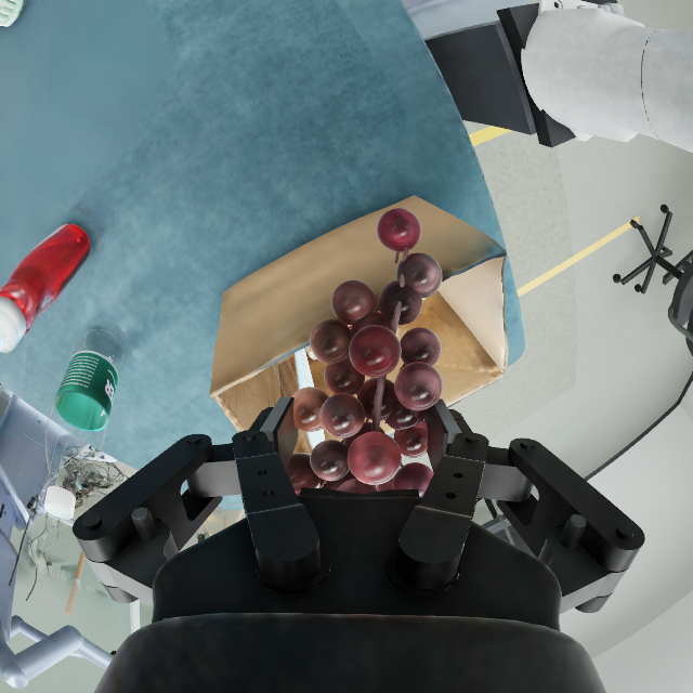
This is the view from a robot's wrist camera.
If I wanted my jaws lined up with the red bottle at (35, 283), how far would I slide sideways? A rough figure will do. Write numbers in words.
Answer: twenty-six centimetres to the left
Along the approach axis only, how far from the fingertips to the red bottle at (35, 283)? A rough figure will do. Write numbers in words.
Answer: four centimetres
